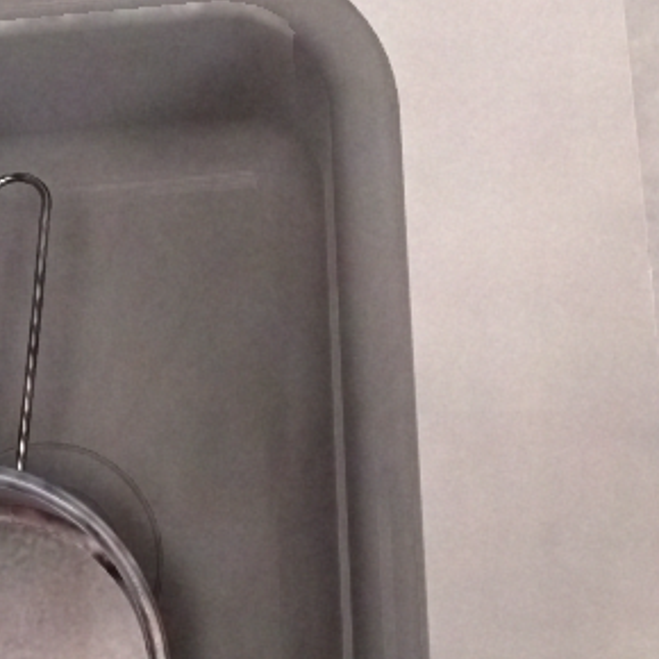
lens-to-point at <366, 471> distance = 23cm
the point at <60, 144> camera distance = 31cm
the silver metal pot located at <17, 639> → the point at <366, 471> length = 11cm
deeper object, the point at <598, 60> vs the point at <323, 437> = the point at <323, 437>
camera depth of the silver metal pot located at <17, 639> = 29cm
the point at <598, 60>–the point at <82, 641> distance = 17cm
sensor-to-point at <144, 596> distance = 26cm
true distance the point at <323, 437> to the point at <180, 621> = 5cm
